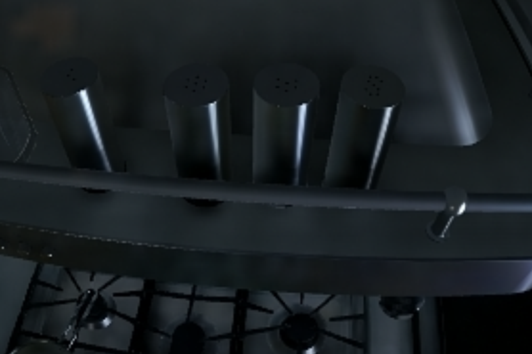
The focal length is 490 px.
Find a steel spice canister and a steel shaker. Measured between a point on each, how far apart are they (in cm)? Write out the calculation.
Steel spice canister: pixel (354, 121), depth ≈ 22.5 cm
Steel shaker: pixel (199, 144), depth ≈ 24.0 cm
Difference in the image plane ≈ 7.5 cm
Depth difference = 24.0 − 22.5 = 1.5 cm
Total distance = √(difference in the image plane² + depth difference²) = √(7.5² + 1.5²) = 7.6 cm
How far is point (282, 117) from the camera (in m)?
0.224
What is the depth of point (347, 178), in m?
0.253
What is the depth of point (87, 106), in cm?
24.2
